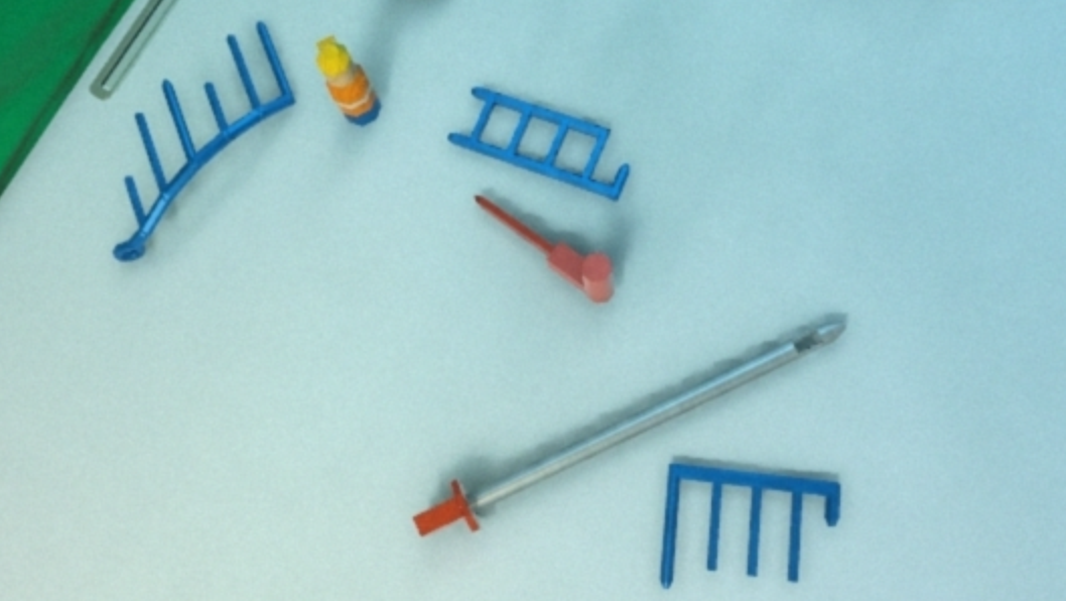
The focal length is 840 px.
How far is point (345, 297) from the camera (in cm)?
45.8
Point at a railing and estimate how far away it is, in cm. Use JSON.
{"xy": [164, 196], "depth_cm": 45.3}
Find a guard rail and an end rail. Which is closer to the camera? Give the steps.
Guard rail: pixel (573, 178), depth ≈ 44.1 cm
End rail: pixel (756, 491), depth ≈ 39.6 cm
Comparison: 39.6 < 44.1
Answer: end rail
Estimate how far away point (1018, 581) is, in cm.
37.5
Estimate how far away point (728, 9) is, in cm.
45.1
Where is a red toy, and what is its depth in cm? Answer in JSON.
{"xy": [577, 267], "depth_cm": 42.3}
